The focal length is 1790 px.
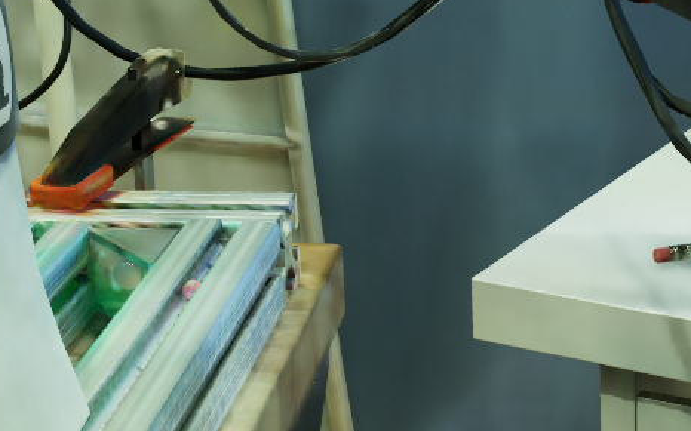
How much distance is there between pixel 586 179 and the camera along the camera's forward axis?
167.4cm

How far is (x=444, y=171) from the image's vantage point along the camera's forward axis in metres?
1.76

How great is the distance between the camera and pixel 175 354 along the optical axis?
581 mm

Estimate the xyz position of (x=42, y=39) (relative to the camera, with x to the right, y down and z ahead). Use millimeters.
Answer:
(-197, -115, 1180)

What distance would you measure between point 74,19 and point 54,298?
0.17m

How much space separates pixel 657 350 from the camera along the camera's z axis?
811 millimetres

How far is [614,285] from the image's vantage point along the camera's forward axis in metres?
0.84

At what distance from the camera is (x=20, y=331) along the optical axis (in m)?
0.48

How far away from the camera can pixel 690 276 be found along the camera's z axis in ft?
2.77

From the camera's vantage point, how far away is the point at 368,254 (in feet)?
6.04

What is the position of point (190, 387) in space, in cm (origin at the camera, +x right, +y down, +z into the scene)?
(-4.9, 5.5, 57.3)

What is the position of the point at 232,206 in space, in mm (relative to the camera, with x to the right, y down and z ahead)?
(-45, -4, 721)

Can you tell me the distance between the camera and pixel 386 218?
1814mm
